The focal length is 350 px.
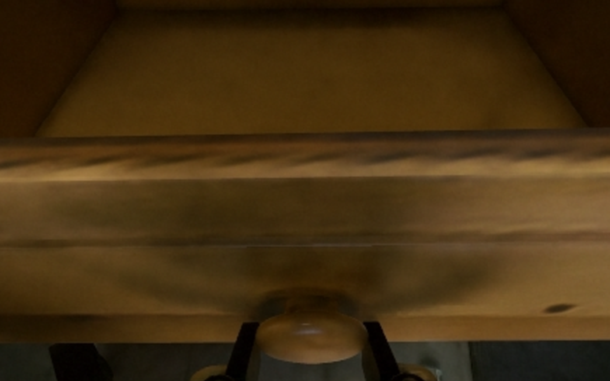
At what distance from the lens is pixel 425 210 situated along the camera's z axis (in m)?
0.10

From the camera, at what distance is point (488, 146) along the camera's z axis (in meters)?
0.10

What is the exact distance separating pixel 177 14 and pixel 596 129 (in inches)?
18.53

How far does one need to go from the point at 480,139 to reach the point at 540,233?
0.122 feet

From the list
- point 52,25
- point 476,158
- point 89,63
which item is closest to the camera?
point 476,158

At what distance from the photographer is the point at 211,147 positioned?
4.02 inches

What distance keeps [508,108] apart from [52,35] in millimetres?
428

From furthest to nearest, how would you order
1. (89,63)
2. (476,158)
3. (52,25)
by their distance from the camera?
(89,63)
(52,25)
(476,158)

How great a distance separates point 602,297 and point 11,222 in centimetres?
21.7

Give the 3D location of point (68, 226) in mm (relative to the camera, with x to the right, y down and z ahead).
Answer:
(-73, 12, 107)

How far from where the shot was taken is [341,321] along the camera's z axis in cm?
12.2

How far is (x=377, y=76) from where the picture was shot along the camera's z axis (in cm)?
35.8

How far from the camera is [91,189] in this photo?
0.320 feet

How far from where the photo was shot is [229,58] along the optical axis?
38.5 cm

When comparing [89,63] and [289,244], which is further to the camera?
[89,63]

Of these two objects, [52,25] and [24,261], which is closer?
[24,261]

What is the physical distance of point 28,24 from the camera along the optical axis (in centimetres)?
31.1

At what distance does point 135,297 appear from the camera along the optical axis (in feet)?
0.46

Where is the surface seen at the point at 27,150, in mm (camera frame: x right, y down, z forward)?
(-81, -11, 103)

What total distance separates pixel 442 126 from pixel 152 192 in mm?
271

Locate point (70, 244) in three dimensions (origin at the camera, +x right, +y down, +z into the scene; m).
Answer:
(-0.075, 0.018, 0.111)

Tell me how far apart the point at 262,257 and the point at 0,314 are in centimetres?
13.6
